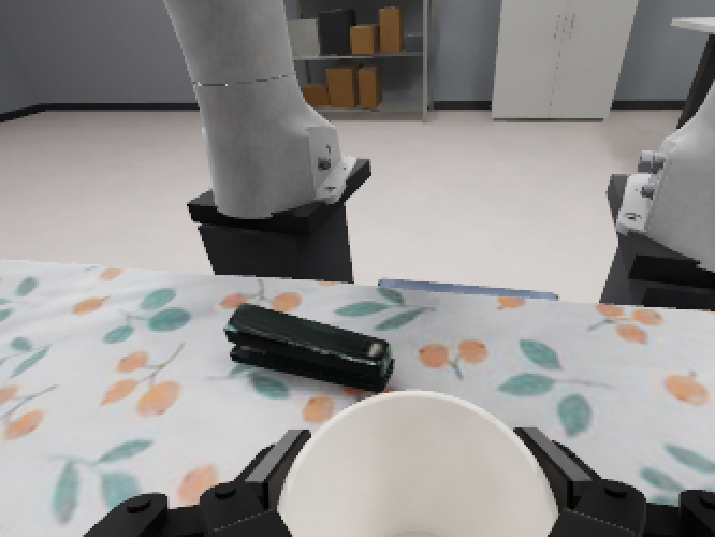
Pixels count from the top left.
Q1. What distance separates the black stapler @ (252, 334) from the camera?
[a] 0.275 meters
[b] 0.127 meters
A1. a

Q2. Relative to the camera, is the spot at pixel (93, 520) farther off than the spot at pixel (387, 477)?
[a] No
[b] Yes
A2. b

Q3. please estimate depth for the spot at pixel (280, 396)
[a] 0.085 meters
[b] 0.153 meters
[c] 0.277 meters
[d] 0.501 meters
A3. c

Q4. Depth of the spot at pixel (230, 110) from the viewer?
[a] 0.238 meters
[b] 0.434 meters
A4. b

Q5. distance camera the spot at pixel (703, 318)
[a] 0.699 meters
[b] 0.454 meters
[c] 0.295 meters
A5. c

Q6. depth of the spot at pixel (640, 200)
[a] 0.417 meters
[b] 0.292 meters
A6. a

